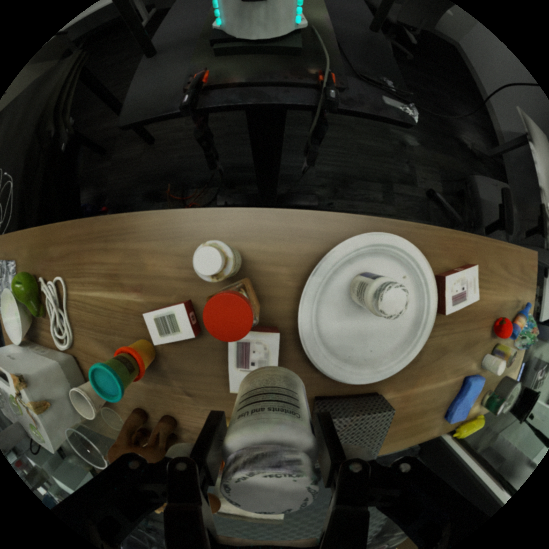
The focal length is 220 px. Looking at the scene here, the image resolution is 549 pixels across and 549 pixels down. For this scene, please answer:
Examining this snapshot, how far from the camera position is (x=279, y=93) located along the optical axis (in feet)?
0.991

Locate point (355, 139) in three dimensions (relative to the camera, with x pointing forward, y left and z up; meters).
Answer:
(1.303, -0.564, 0.942)

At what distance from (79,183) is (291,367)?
1.041m

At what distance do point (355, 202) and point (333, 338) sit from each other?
1.255 meters

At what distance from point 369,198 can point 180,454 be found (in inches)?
60.83

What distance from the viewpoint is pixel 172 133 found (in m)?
1.259

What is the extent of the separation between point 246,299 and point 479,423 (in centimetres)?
65.4

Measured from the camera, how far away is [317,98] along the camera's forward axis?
0.305m

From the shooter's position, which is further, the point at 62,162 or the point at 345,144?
the point at 345,144

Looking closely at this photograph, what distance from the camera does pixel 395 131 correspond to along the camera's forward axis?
130.3 cm

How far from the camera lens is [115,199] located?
1276 millimetres

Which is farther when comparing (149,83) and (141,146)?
(141,146)

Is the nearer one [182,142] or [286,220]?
[286,220]

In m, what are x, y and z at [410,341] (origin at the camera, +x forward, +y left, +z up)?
(0.291, -0.210, -0.103)

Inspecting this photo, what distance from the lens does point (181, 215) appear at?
0.280 meters

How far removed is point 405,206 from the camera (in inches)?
52.95

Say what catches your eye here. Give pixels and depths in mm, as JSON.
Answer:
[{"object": "green avocado", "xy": [30, 298], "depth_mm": 246}, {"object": "office chair", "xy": [499, 221], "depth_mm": 677}]

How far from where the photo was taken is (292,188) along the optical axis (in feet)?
4.319
